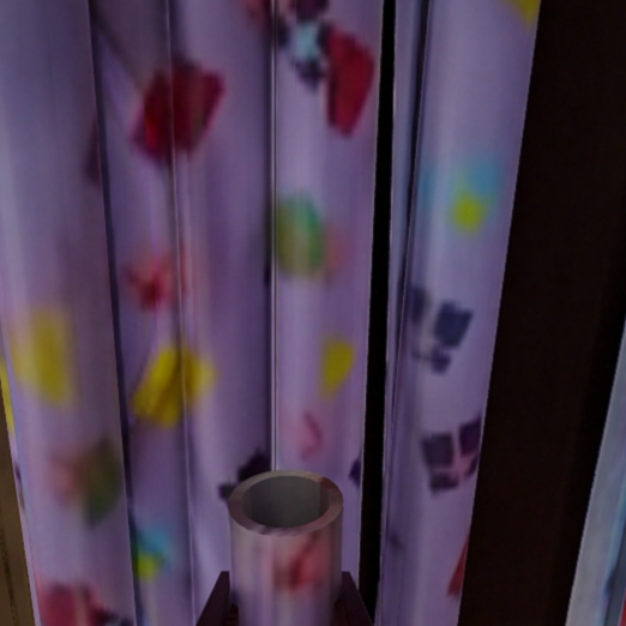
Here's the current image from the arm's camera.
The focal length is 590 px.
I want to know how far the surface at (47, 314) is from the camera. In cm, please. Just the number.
14.2
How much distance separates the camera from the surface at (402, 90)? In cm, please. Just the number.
16.7
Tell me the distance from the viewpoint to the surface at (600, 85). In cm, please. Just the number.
18.2
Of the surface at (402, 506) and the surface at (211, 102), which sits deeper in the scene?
surface at (402, 506)
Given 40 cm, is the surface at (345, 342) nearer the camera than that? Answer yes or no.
Yes.
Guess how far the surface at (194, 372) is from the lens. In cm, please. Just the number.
17.7
